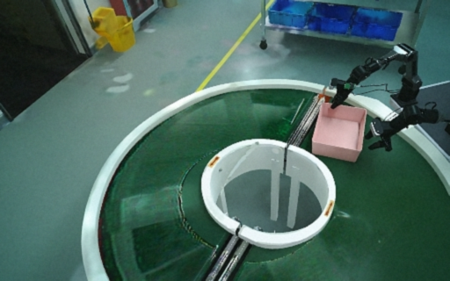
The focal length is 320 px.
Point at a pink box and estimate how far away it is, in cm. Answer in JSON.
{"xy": [331, 140], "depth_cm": 169.9}
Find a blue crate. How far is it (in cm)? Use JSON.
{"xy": [363, 27], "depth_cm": 306.6}
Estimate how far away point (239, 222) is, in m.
1.43
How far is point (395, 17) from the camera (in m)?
3.13
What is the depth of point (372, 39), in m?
3.08
